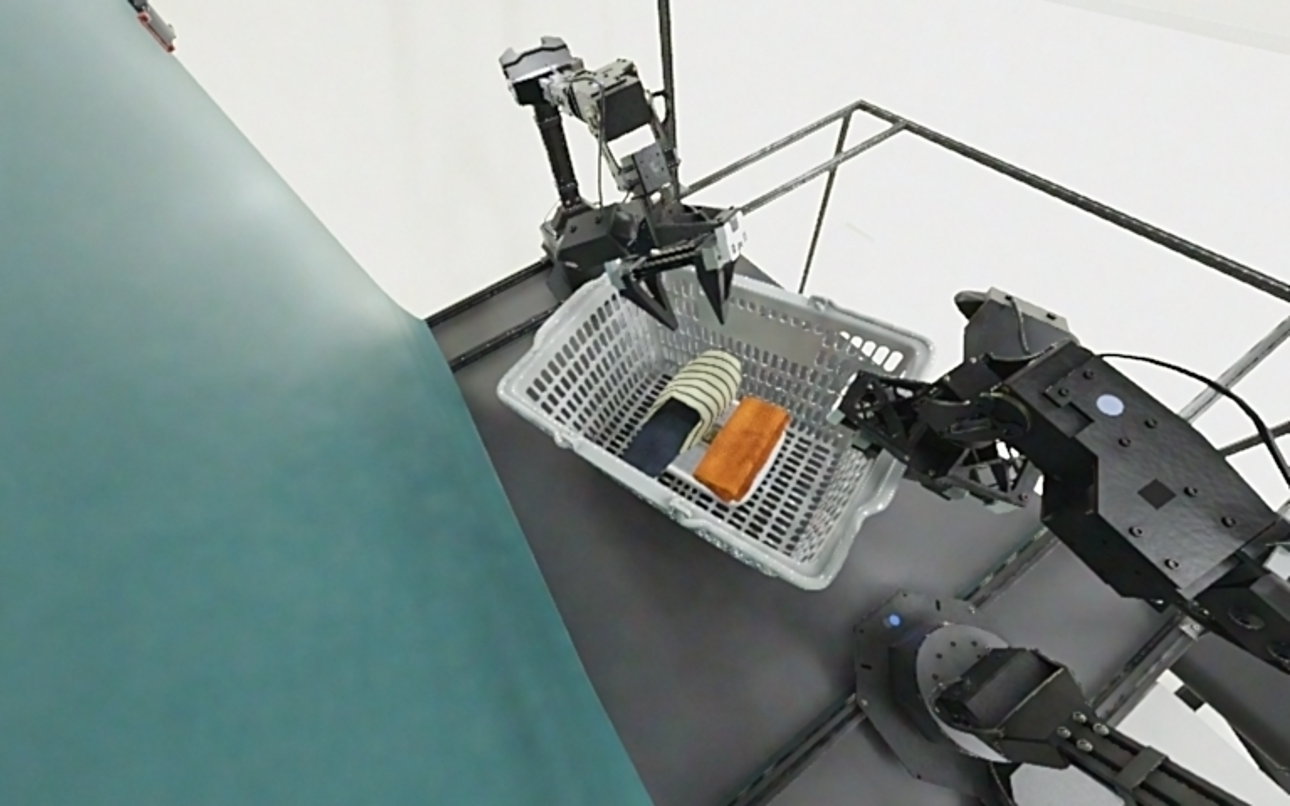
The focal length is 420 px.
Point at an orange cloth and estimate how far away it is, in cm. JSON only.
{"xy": [729, 454], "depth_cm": 60.2}
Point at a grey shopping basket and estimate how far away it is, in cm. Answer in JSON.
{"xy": [832, 558], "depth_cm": 37.9}
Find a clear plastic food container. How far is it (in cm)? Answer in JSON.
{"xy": [689, 464], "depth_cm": 63.1}
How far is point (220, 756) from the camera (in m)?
0.159
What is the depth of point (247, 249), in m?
0.418
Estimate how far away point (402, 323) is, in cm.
84.7
